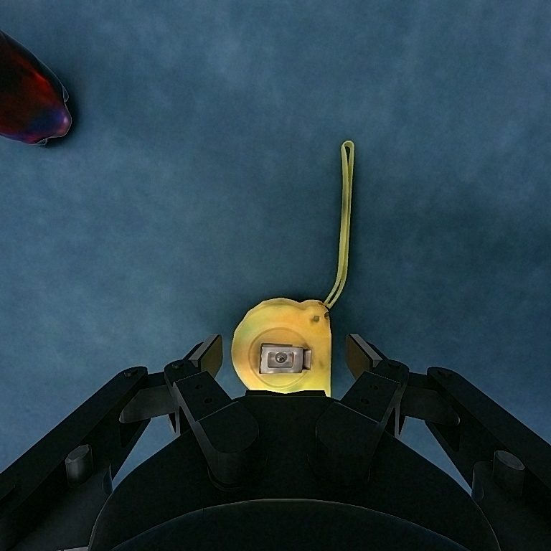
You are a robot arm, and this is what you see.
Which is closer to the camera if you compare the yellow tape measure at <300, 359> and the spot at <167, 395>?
The spot at <167, 395>.

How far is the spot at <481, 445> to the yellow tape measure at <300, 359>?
79 mm.

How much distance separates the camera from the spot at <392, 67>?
142 mm.

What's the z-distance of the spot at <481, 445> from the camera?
61 mm.

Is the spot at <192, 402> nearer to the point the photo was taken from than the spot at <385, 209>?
Yes.

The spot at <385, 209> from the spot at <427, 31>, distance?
121 mm.

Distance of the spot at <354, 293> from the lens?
158 mm.

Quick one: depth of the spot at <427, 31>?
139 mm.

